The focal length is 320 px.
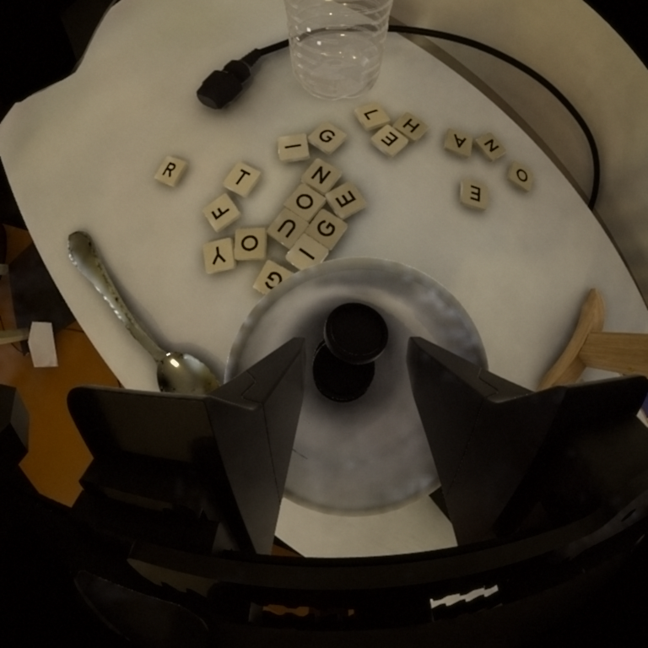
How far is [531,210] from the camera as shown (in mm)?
185

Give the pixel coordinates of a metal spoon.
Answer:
(184,375)

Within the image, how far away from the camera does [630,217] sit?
0.190 m

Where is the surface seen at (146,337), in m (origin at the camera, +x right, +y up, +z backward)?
(-0.113, -0.008, -0.179)

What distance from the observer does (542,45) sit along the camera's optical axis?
0.140 metres

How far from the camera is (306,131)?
0.614 feet

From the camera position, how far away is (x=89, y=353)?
2.669ft

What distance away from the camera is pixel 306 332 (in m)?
0.180

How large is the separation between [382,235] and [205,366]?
13.4 cm

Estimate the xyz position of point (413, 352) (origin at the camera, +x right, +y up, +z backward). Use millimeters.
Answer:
(30, -9, -102)

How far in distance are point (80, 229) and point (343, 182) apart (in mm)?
206

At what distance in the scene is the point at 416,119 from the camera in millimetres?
181

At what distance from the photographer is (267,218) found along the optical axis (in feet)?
0.615

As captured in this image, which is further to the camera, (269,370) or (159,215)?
(159,215)

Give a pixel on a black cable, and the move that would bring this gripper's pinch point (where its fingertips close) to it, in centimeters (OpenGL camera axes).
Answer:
(483, 49), offset (10.6, 21.2, -3.4)

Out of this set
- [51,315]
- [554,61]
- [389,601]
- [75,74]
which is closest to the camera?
[389,601]

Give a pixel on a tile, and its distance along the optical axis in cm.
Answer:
(296, 146), 18.2 cm

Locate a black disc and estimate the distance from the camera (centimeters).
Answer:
(364, 340), 15.6 centimeters

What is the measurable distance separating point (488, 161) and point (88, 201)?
309mm

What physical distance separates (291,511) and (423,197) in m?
0.227

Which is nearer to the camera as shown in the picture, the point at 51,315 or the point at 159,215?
the point at 159,215
